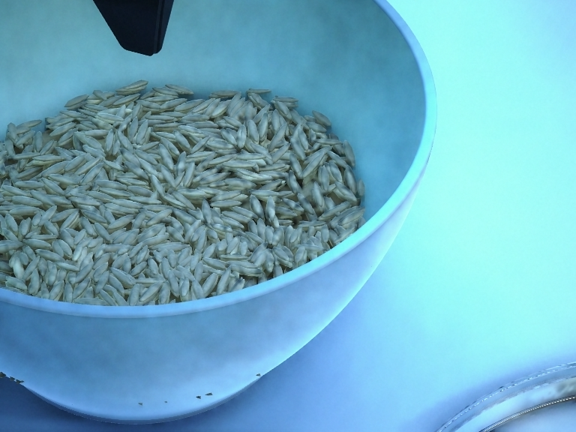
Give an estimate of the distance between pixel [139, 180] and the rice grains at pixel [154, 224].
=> about 0.018 m
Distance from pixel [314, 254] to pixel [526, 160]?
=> about 0.106 m
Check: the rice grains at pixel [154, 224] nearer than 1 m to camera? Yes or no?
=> yes
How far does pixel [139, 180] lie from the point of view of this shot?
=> about 0.506 m
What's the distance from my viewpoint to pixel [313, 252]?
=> about 0.479 m
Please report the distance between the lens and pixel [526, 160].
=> about 0.557 m
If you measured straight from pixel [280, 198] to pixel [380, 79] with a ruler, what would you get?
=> about 0.043 m
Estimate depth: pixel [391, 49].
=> about 0.484 m
